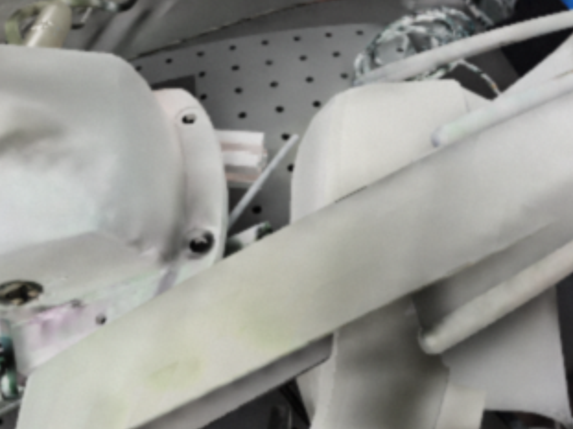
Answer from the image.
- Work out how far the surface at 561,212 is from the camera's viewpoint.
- approx. 13cm
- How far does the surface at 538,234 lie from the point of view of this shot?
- approx. 13cm
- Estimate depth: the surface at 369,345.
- approx. 12cm
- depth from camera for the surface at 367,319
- approx. 13cm
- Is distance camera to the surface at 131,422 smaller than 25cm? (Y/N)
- Y
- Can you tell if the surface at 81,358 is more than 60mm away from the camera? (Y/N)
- Y
